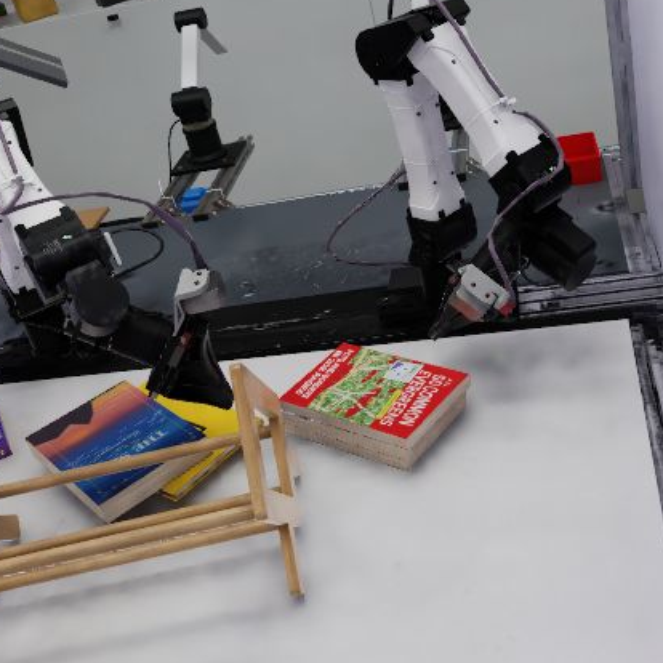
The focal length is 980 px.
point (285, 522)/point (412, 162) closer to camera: Point (285, 522)
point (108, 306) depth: 1.01 m
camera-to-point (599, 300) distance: 1.33 m
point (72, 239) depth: 1.07 m
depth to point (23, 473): 1.30 m
